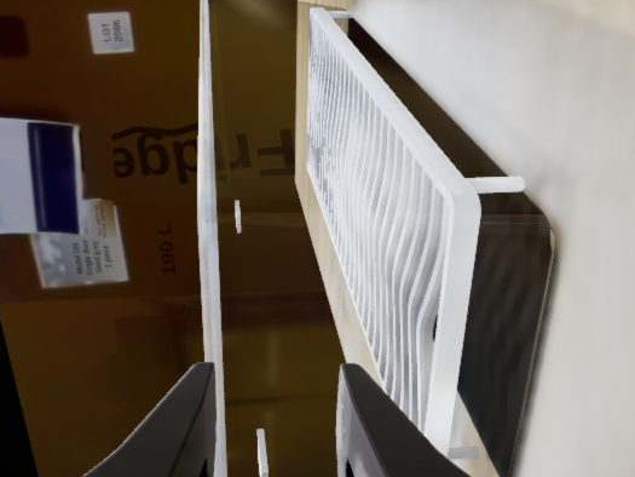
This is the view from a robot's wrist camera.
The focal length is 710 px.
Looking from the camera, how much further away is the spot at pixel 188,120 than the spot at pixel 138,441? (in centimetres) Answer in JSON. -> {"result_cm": 106.9}
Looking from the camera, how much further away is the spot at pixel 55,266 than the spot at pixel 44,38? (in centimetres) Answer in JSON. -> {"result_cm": 19.4}
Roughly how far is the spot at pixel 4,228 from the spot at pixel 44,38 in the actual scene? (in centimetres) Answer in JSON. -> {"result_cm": 34.0}
